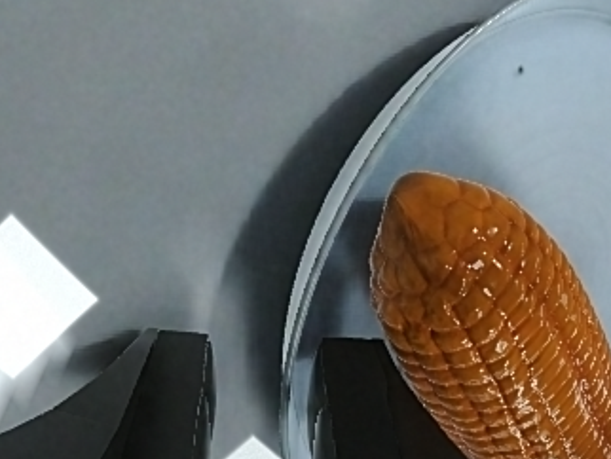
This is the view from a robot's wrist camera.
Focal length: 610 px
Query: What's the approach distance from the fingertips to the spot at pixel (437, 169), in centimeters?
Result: 2.4 cm
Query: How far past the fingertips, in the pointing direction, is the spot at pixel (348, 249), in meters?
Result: 0.016 m
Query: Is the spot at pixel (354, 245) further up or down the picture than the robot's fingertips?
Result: up
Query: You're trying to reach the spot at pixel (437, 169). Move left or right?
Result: right
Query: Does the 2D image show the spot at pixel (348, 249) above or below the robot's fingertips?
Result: above
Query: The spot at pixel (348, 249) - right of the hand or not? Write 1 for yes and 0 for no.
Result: 1
